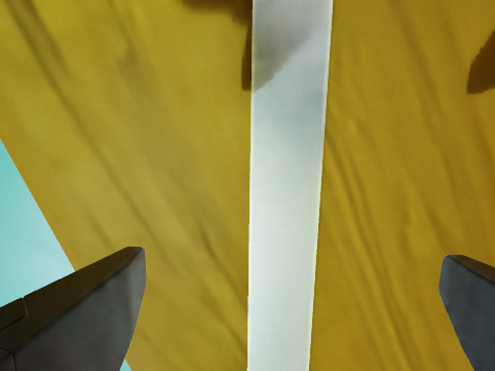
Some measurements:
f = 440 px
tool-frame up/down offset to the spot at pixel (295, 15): Up: 6.3 cm.
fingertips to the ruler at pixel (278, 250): 6.4 cm.
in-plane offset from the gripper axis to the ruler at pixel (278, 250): Right: 0.1 cm / down: 2.4 cm.
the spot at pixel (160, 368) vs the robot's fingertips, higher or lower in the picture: Lower.
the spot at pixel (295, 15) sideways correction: Right: 0.4 cm.
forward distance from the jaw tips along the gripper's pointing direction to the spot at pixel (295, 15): 5.7 cm.
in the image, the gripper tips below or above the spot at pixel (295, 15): Below.
